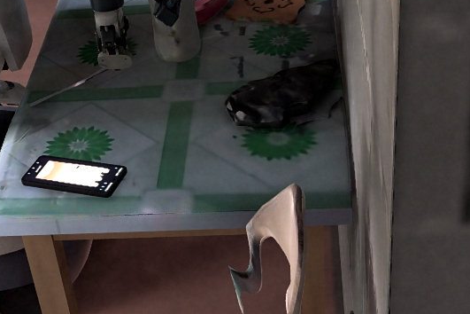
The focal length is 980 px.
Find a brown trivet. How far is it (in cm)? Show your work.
Location: (283, 11)
Edges: (234, 1), (305, 7)
Size in the image = sqrt((305 - 234)^2 + (7 - 1)^2) = 71 px
Physical size ≈ 14.5 cm
Depth = focal length * physical size / size in the image = 980 * 14.5 / 71 = 200.1 cm
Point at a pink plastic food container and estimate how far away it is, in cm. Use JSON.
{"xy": [205, 14], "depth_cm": 193.2}
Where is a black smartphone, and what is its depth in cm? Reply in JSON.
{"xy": [52, 176], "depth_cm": 157.5}
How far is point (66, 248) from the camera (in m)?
2.140
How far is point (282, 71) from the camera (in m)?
1.716
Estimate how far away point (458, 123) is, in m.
0.819
